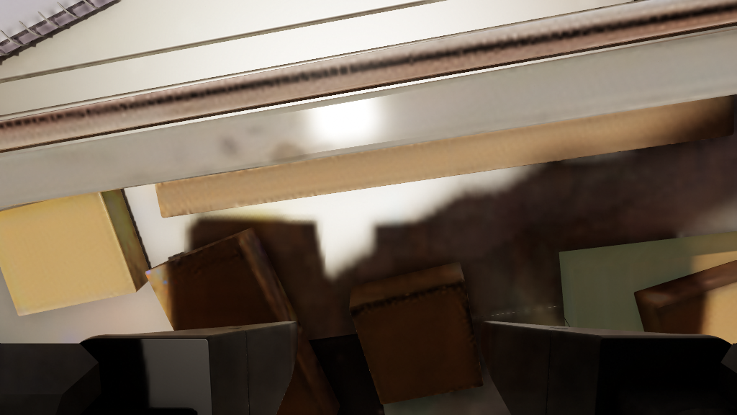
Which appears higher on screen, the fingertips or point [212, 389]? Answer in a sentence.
In the photo, the fingertips appear higher than point [212, 389].
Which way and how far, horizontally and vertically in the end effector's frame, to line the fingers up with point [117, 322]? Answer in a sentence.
The gripper should go 4.7 inches to the left and 0.6 inches down.
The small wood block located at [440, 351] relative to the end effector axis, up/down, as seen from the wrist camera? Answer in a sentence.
You need 0.8 inches down.
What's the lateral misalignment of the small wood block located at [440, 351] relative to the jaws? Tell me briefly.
Roughly 0.9 inches to the right.
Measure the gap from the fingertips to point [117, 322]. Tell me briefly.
Roughly 5.1 inches.
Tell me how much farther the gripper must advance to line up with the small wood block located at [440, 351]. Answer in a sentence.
I'd say 1.0 inches.
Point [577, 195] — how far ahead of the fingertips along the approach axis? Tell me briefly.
Roughly 1.4 inches ahead of the tips.
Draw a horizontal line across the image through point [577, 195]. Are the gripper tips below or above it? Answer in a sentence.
In the image, the gripper tips are below point [577, 195].
